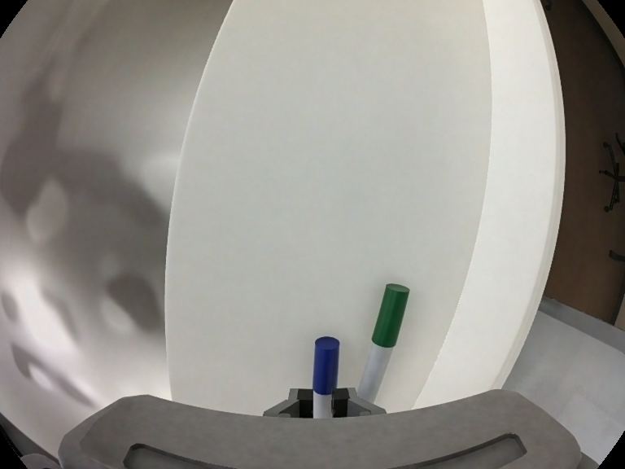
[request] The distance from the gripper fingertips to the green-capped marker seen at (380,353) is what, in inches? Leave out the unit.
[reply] 2.0
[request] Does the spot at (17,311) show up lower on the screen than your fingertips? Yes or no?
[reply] no
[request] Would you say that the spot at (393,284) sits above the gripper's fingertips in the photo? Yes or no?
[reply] yes
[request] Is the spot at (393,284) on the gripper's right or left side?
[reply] right
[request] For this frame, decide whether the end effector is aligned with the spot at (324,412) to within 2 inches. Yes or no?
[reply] yes
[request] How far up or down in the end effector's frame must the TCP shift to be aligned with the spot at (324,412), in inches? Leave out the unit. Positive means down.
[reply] 1.2
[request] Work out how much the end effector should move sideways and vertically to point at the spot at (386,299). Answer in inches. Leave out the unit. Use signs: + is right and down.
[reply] 1.7, -2.5
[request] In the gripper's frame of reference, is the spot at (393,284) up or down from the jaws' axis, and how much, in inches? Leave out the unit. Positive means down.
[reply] -2.8
